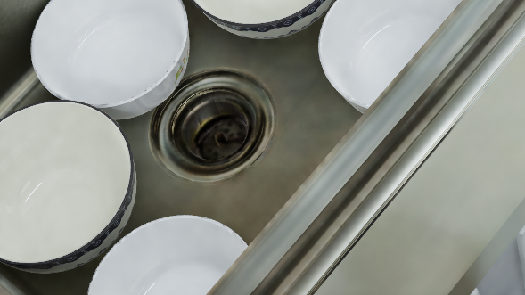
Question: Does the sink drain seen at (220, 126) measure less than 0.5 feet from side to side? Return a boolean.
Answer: true

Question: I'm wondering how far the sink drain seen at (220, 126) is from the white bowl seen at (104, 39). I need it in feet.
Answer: about 0.4 feet

